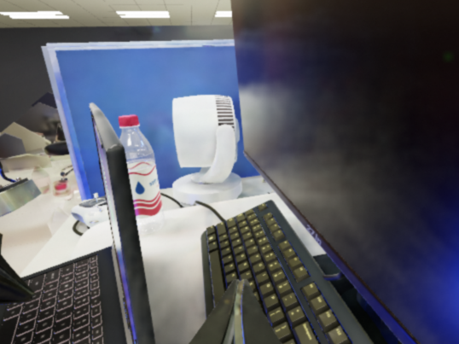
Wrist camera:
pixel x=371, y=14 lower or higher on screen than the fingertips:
Higher.
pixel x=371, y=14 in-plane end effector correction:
6.5 cm right / 10.8 cm up.
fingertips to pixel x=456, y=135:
8.1 cm right / 5.5 cm up / 1.5 cm forward.
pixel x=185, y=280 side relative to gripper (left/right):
Left.
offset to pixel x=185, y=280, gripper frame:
9.5 cm left / 19.6 cm down / 25.3 cm forward.
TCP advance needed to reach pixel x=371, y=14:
6.3 cm.
